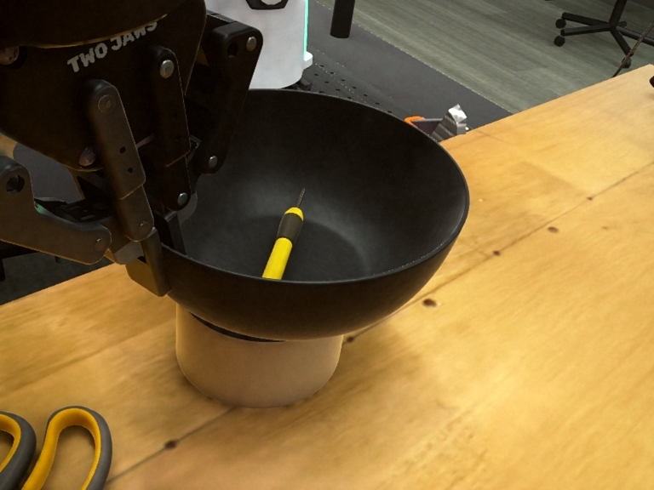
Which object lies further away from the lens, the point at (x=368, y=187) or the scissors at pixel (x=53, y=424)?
the point at (x=368, y=187)
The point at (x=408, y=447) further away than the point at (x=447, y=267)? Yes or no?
no
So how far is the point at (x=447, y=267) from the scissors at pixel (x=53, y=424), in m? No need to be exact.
0.28 m
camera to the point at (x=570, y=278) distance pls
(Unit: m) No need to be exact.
0.50 m
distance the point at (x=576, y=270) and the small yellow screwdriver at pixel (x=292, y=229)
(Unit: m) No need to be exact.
0.25 m
